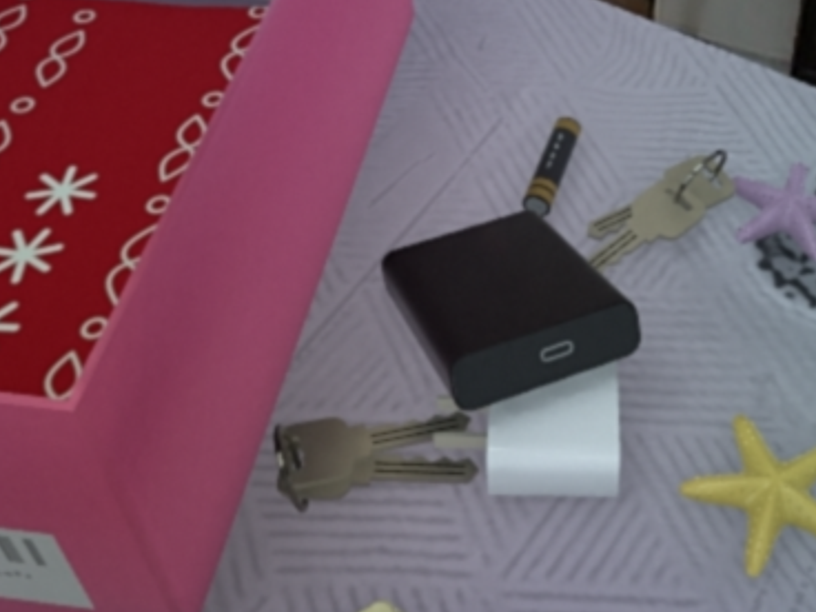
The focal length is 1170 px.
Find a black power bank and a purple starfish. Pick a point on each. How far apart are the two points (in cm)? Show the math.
Black power bank: pixel (484, 347), depth ≈ 31.5 cm
Purple starfish: pixel (790, 205), depth ≈ 40.9 cm
Offset in the image plane ≈ 10.6 cm
Depth offset = 40.9 - 31.5 = 9.4 cm
Total distance = sqrt(offset in the image plane^2 + depth offset^2) = sqrt(10.6^2 + 9.4^2) = 14.2 cm
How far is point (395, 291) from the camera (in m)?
0.364
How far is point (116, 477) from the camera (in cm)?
25.0
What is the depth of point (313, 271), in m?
0.384
